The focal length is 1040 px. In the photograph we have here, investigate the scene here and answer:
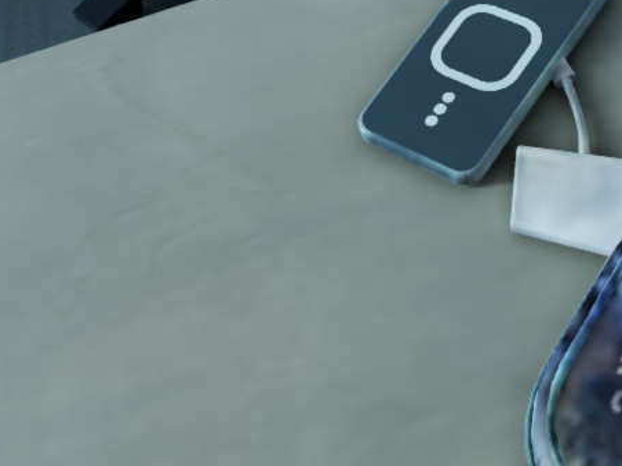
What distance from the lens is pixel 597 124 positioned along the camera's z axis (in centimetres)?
51.1

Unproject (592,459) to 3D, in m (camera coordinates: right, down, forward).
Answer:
(0.106, 0.086, 0.391)

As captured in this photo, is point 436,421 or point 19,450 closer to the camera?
point 436,421

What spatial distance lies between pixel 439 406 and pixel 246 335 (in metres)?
0.10

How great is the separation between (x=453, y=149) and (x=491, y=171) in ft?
0.07

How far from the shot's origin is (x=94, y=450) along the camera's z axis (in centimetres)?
49.4

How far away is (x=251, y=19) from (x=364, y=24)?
6.8cm

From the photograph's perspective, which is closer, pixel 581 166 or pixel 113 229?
pixel 581 166

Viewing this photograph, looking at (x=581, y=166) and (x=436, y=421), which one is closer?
(x=436, y=421)

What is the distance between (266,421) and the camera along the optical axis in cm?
47.9

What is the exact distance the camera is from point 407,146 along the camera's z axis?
0.52 meters

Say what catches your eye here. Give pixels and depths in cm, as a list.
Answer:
- grey phone (472, 55): 53.8 cm
- white adapter (593, 192): 48.4 cm

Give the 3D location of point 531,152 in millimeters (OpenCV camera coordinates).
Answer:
(107, -39, 503)

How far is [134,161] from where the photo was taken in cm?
57.3

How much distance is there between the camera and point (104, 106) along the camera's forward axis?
59.8cm

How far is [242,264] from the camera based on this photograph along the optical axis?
0.52m

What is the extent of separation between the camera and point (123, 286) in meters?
0.54

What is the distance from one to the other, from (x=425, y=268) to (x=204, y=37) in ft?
0.67
